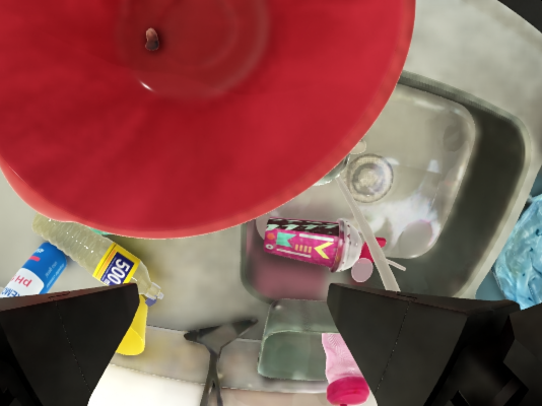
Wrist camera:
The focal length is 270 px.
Q: I'd like the distance from the camera to the spot at (107, 50).
A: 0.19 m.
Q: Move the end effector until it points at the black squeegee seen at (228, 331) — how far in each direction, sideways and vertical?
A: Left by 0.01 m, down by 0.22 m.
Q: Left/right offset of the pink tumbler seen at (312, 240) with respect to the end effector?
A: Right by 0.12 m.
Q: What's the distance from the claw tips to the spot at (199, 362)?
A: 0.37 m.
